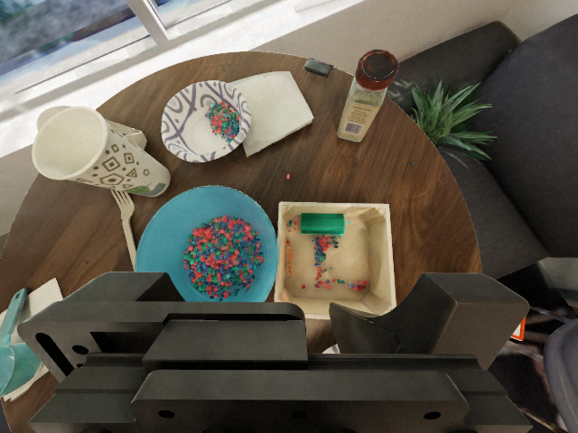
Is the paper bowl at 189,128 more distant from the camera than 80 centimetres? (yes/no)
no

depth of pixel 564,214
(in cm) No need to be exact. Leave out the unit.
72

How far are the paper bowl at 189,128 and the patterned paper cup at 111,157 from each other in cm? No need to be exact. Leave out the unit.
15

